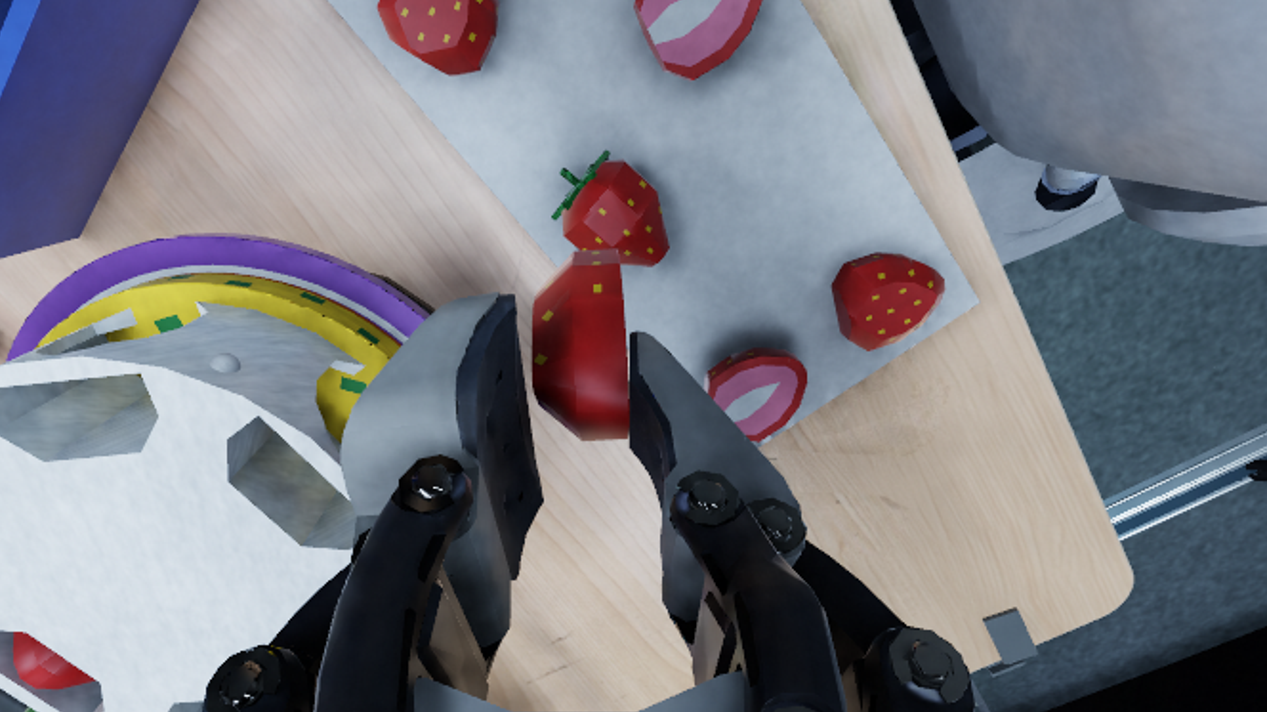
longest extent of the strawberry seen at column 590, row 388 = 4 cm
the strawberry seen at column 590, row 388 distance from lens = 11 cm
